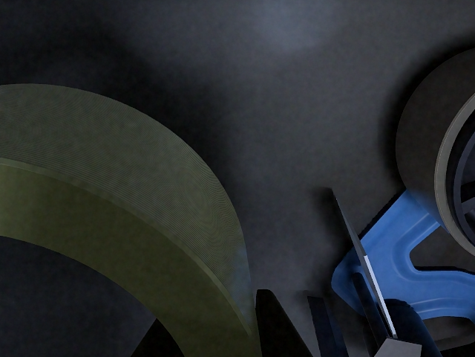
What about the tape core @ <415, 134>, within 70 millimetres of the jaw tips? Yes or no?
No.

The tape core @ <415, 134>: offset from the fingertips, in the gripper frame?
78 millimetres to the right, then 11 millimetres down, then 106 millimetres forward.

